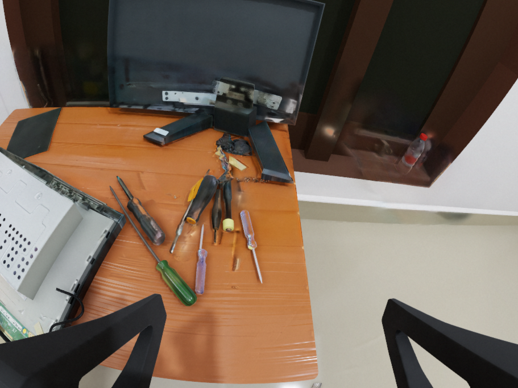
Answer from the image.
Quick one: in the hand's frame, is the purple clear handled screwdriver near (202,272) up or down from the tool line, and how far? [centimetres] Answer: 9.2 down
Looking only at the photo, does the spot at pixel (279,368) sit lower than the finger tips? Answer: Yes
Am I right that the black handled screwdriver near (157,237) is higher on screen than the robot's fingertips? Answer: Yes
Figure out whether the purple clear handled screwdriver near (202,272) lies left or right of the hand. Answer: left
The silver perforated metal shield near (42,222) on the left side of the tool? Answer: Yes
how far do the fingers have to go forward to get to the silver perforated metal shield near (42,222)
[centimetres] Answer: 11.6
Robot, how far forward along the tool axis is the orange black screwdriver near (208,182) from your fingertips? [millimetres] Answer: 252
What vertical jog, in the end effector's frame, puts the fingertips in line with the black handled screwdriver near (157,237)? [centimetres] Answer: 5.7 down
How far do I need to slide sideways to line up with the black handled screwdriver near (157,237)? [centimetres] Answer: 14.3 left
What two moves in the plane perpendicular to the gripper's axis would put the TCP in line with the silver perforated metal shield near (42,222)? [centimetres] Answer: 28.1 left, 2.0 down
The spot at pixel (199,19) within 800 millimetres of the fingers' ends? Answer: Yes
